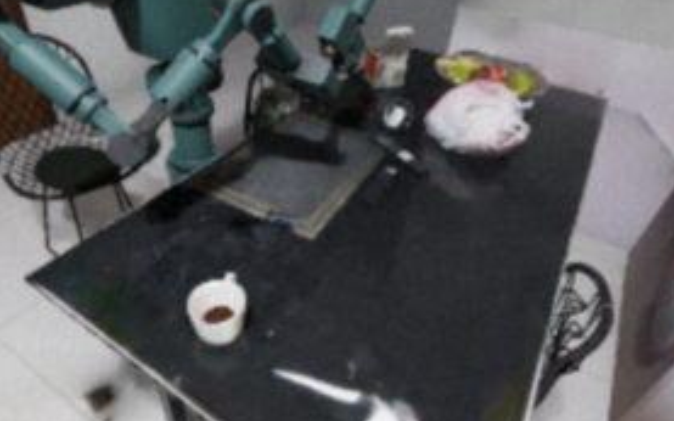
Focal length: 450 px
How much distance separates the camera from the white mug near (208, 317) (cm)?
Around 71.8 cm.
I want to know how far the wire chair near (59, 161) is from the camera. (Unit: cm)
It's roughly 156.2 cm from the lens.
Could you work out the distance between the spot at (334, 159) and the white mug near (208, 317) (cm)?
The distance is about 55.5 cm.
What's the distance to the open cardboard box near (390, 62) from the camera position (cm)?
146.9 cm from the camera.
